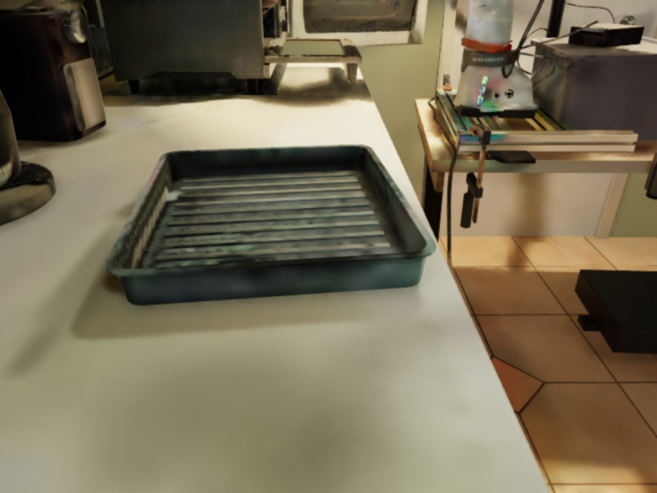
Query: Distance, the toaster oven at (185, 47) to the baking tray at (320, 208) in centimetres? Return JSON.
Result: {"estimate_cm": 62.3}
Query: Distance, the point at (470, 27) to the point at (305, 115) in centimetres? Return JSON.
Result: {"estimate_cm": 65.0}
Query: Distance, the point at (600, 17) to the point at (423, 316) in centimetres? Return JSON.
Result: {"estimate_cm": 216.0}
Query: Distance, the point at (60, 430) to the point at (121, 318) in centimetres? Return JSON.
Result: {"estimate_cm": 9.7}
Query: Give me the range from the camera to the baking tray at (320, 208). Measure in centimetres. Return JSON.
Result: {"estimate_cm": 50.5}
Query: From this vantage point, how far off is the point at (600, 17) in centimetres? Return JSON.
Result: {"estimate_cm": 199.0}
